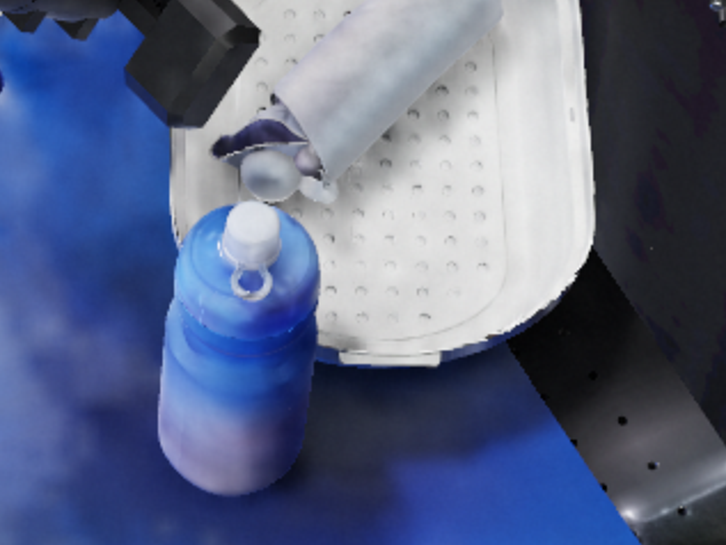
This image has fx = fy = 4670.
Q: Estimate depth: the blue water bottle @ column 214, row 388.
A: 2.26 meters
Q: How far off is the spot at pixel column 592, row 372 from whoever took this picture?
A: 2.42 meters
Q: i need the depth for the spot at pixel column 76, row 303
A: 2.42 meters
Q: From this vantage point, how far off is the spot at pixel column 301, row 436?
A: 2.34 meters
Q: What's the 3D distance the blue water bottle @ column 214, row 388 to the spot at pixel column 592, row 372?
A: 0.25 meters
Q: Measure how far the spot at pixel column 56, row 319 and the spot at pixel column 317, row 28 are from each other.
A: 0.23 meters
Q: At what distance from the camera does the spot at pixel column 612, row 330 appear?
A: 2.44 meters
Q: If you stretched a string from the spot at pixel column 46, row 291 straight to the spot at pixel column 301, row 436, how long would it be?
A: 0.17 meters
